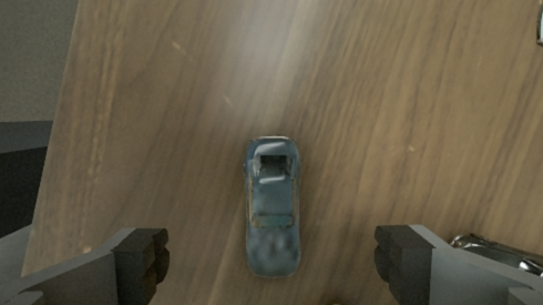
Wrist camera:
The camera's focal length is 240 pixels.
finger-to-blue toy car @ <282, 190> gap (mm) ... 26
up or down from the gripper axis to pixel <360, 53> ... up
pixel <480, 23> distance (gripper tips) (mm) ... 146
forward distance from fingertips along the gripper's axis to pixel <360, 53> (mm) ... 43
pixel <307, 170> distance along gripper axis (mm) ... 43
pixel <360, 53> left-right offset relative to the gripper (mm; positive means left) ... -46
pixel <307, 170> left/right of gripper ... right
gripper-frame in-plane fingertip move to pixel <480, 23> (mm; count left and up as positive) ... (-105, 92)
